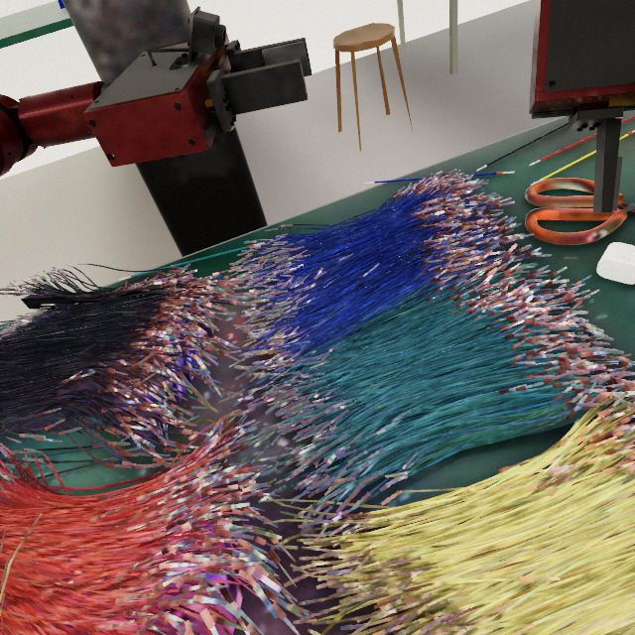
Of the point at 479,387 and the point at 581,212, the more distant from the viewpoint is the point at 581,212.
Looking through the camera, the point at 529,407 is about 28.3 cm away.
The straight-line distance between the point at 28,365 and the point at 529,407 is 37.0 cm.
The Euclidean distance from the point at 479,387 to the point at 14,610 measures 28.6 cm.
